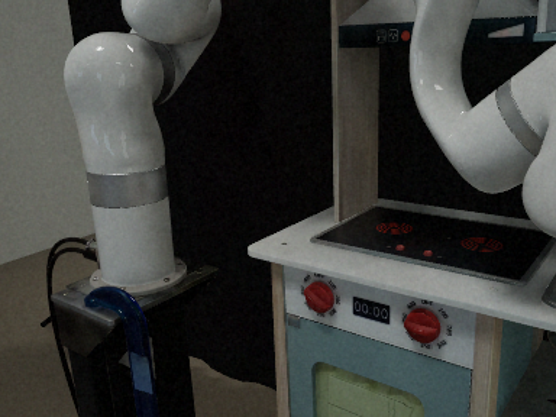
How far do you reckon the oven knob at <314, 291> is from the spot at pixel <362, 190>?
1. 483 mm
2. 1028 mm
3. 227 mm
3.
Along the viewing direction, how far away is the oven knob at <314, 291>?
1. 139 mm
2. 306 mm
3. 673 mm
3.
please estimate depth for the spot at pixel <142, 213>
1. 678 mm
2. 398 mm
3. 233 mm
1.
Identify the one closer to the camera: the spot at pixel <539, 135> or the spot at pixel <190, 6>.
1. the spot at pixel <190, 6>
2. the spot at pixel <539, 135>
2.
